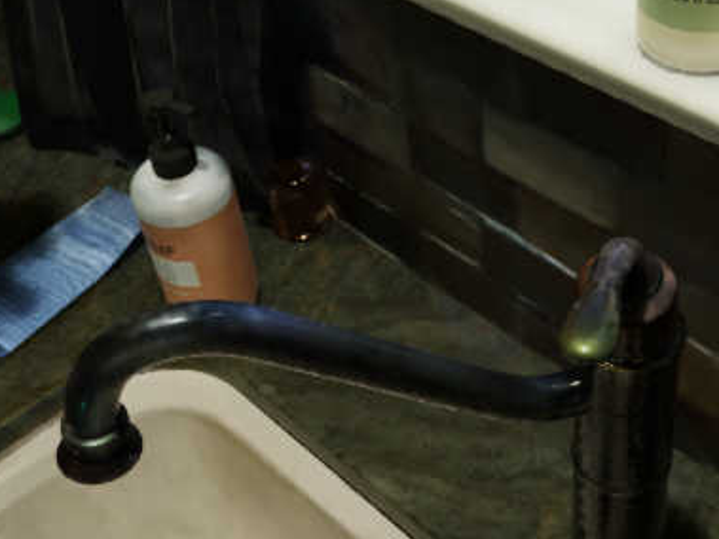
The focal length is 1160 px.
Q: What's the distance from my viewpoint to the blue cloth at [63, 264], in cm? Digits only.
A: 88.2
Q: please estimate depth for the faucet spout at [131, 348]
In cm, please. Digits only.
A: 45.9
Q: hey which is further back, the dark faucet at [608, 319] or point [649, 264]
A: point [649, 264]
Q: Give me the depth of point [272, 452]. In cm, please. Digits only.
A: 78.8
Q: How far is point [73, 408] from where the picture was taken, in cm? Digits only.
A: 47.6
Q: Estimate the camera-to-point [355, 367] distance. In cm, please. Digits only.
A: 48.8
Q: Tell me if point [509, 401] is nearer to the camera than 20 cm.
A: no
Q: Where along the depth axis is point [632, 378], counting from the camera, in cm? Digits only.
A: 50.4
